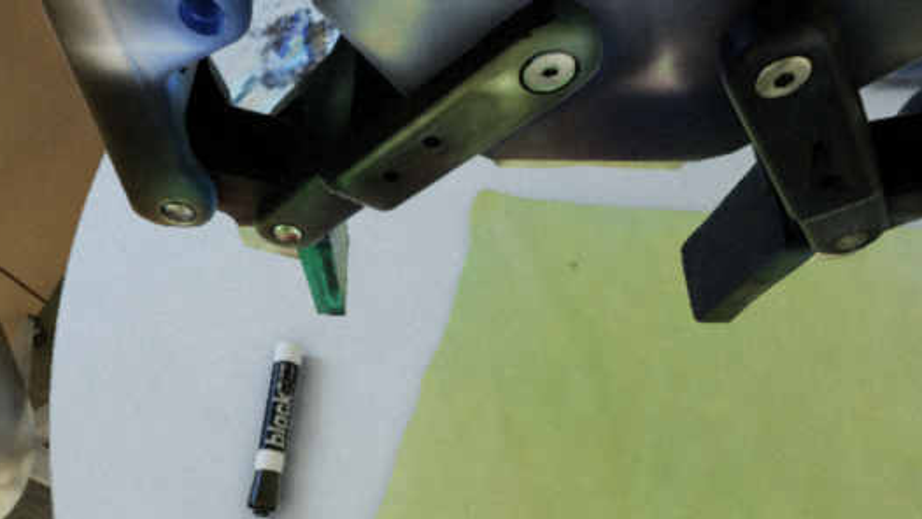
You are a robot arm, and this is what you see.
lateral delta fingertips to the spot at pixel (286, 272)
left 11 cm

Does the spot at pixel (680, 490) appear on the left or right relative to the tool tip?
right

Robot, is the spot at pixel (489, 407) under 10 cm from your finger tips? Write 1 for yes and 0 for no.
0

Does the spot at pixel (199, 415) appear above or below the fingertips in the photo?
below

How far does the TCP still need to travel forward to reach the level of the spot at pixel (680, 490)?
21 cm

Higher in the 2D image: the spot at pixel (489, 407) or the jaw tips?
the jaw tips

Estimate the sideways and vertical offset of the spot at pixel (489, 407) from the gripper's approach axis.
right 3 cm, then up 4 cm

